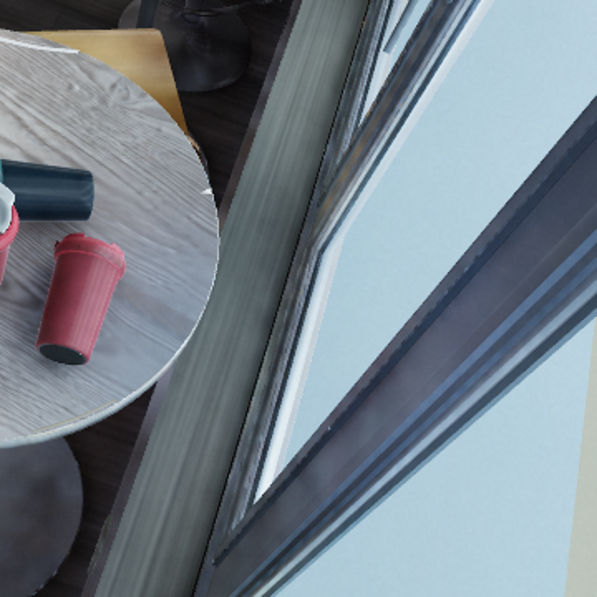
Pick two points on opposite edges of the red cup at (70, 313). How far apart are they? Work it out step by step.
Real size ~ 14.8 cm
Edges: (55, 361), (96, 238)
Size in pixels = sqrt((96 - 55)**2 + (361 - 238)**2) = 130 px
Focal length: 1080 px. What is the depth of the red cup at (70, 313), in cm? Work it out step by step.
Distance from the camera = focal length * real size / size in pixels = 1080 * 14.8 / 130 = 123.0 cm
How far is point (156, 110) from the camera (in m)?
1.47
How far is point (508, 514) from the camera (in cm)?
152.5
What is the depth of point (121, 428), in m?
2.37
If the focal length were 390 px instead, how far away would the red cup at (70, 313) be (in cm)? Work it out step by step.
Distance from the camera = focal length * real size / size in pixels = 390 * 14.8 / 130 = 44.4 cm
